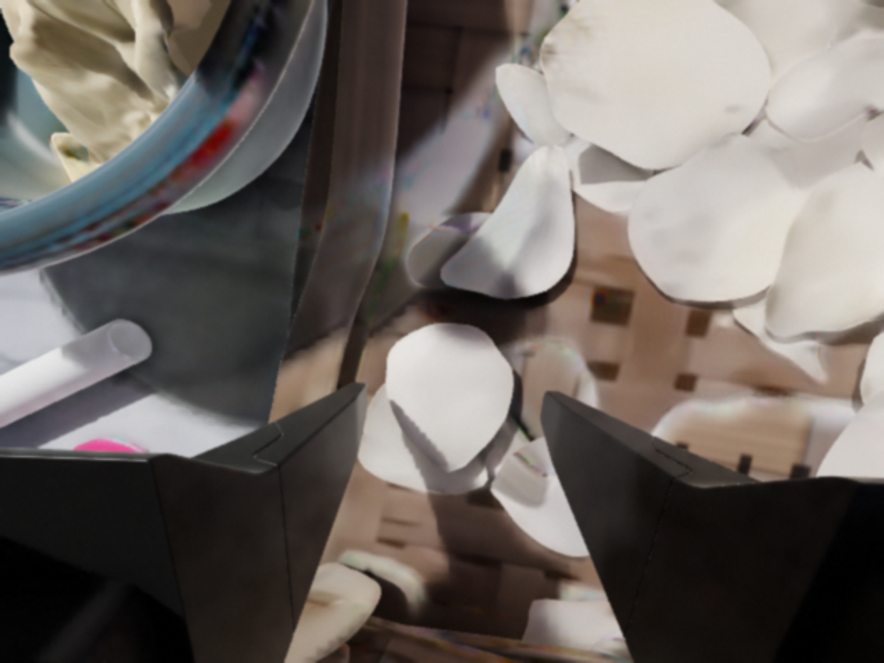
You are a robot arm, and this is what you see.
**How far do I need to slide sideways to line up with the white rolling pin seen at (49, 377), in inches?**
I'd say 6.6 inches left.

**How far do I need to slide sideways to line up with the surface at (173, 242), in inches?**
I'd say 4.9 inches left.

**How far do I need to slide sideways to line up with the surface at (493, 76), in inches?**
I'd say 0.6 inches right.

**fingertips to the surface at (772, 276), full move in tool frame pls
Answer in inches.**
Move the gripper 4.1 inches right, 1.4 inches up and 0.6 inches forward.

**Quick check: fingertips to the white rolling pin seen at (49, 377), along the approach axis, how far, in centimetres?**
I'd say 4.3 centimetres.

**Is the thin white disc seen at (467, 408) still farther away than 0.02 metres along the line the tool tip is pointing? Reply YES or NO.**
NO

